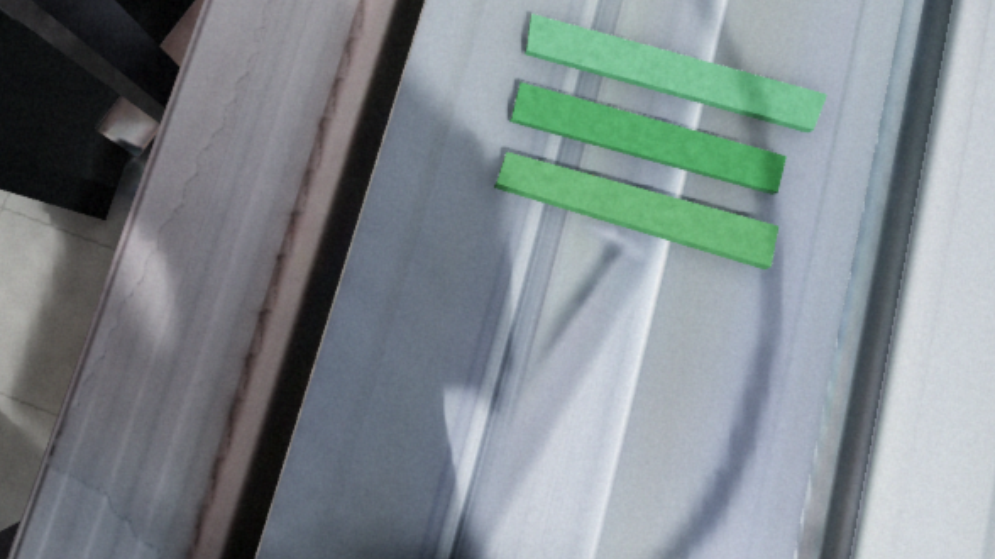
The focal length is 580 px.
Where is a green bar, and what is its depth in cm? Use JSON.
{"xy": [527, 114], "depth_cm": 16.3}
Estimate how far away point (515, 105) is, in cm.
16.3
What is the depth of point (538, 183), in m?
0.160
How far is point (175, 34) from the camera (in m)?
1.040
